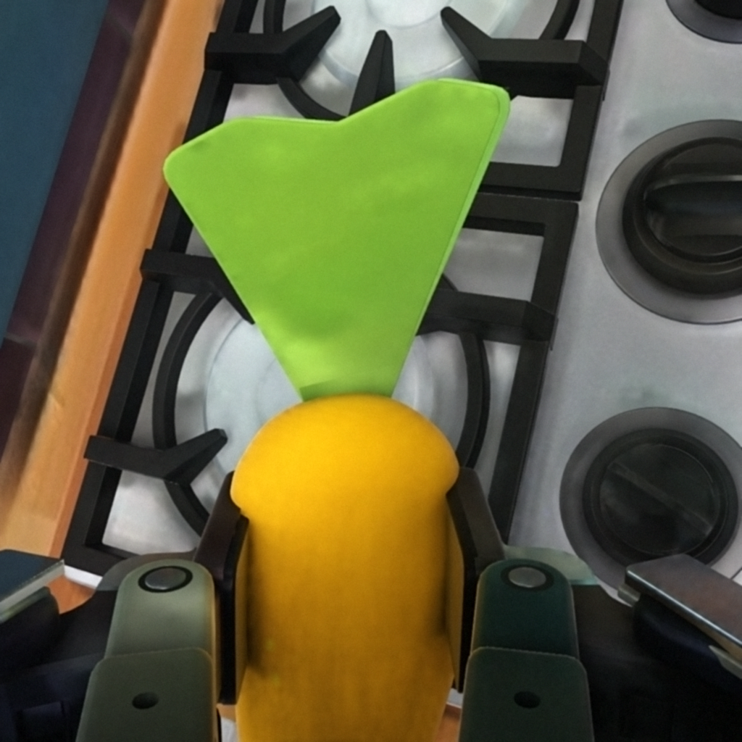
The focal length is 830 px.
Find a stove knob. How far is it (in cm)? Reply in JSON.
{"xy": [680, 493], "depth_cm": 20.3}
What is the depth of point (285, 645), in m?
0.126
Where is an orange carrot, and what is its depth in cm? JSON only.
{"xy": [317, 614], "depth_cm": 12.5}
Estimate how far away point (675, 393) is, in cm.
22.3
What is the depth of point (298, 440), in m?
0.129
